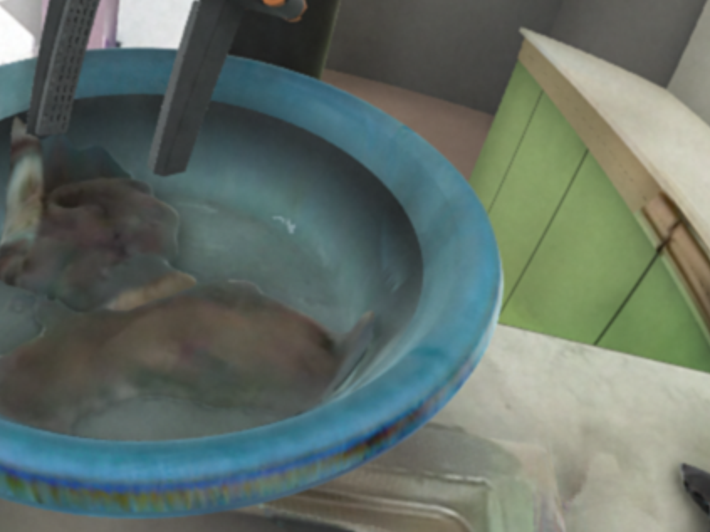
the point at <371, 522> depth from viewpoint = 25.3 centimetres
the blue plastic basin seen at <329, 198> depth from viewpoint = 34.7 centimetres
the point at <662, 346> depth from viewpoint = 77.9 centimetres
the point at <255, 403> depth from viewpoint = 25.0 centimetres
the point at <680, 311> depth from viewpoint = 75.4 centimetres
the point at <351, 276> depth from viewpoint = 32.9 centimetres
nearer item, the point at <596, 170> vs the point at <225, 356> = The point at <225, 356>
